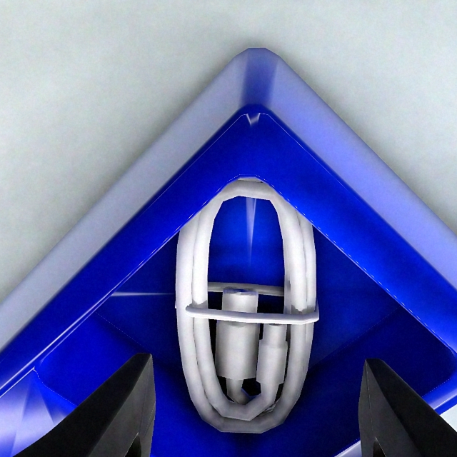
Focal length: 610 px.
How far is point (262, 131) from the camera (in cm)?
9.9
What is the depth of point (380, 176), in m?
0.124
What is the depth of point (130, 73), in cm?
12.7
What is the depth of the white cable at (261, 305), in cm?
13.8
